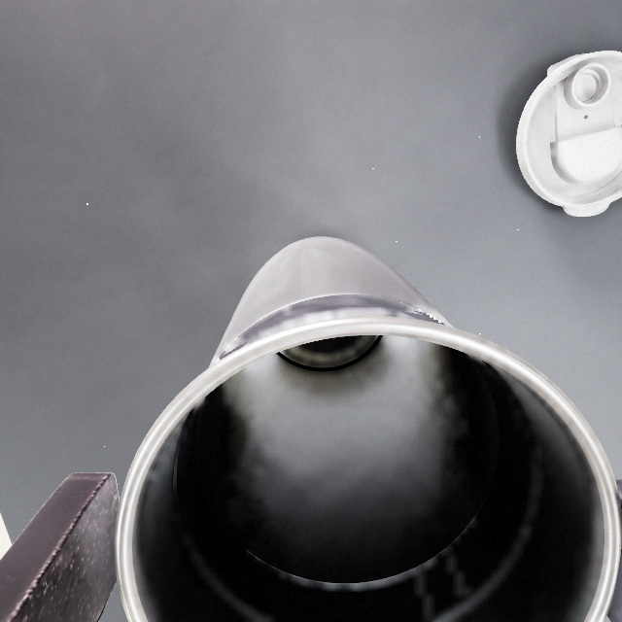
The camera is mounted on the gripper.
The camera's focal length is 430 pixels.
> How far is the spot at pixel (529, 15) from me, looking through this camera in inches? No need to be exact. Leave out the unit.
10
> How much more depth does the spot at pixel (185, 57) have than the spot at pixel (535, 375) in inches? No need to be exact. Leave out the unit.
8
> Using depth, how far is the spot at pixel (345, 338) from the spot at pixel (202, 131) in inches? No need to be exact. Leave out the unit.
6
